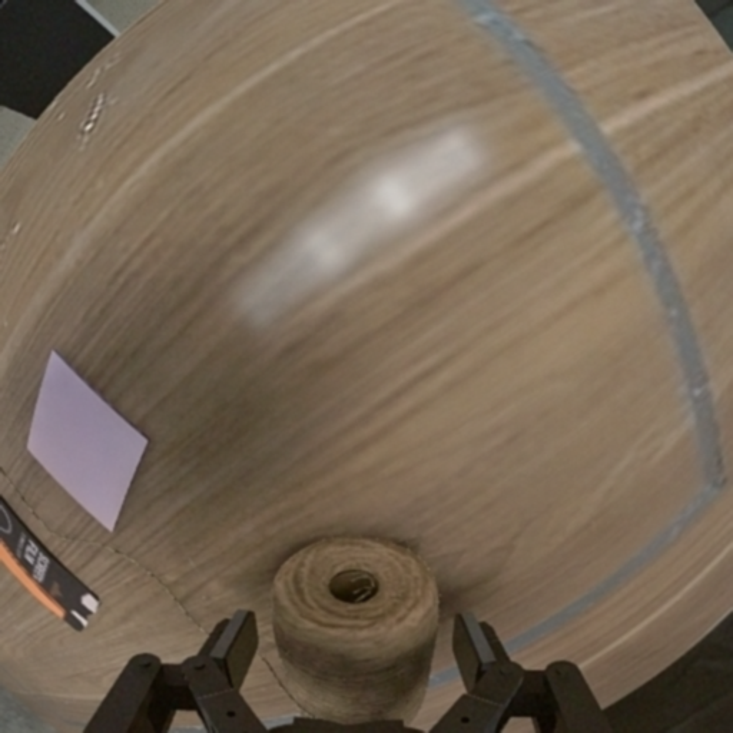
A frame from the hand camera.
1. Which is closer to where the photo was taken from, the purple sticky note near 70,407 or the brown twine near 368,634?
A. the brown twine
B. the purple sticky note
A
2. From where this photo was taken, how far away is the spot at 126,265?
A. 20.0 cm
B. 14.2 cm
B
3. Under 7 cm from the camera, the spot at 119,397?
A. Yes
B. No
B
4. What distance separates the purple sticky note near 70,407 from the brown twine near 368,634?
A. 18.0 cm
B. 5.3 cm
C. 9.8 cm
A
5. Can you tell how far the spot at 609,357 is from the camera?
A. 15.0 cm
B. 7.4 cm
A
